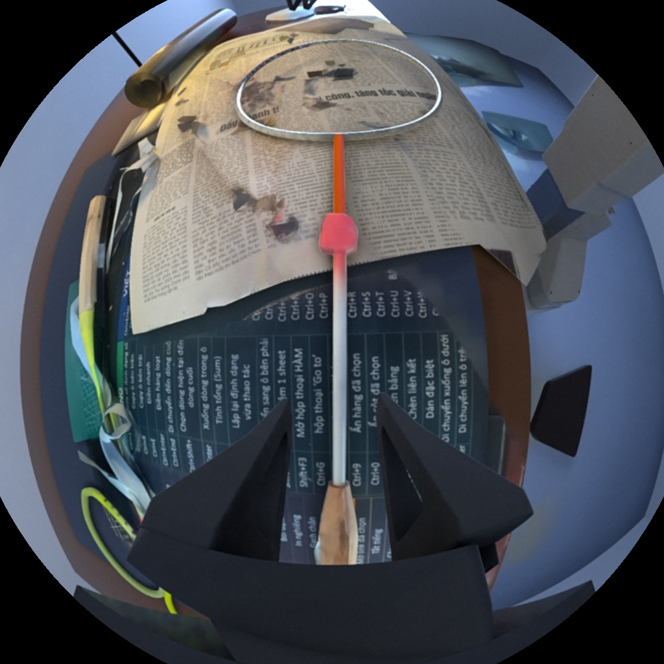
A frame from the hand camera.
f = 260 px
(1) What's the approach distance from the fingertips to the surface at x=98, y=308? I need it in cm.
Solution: 8.2 cm
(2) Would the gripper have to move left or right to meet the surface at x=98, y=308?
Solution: left
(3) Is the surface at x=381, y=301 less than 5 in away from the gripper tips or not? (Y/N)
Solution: Y
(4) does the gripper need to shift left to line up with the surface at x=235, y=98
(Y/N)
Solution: Y
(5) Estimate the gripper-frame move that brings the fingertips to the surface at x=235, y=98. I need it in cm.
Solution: left: 10.1 cm, up: 21.6 cm, forward: 18.4 cm
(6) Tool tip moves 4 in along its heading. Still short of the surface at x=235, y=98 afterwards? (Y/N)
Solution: Y
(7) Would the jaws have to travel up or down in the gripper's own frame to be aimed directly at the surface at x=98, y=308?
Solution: up
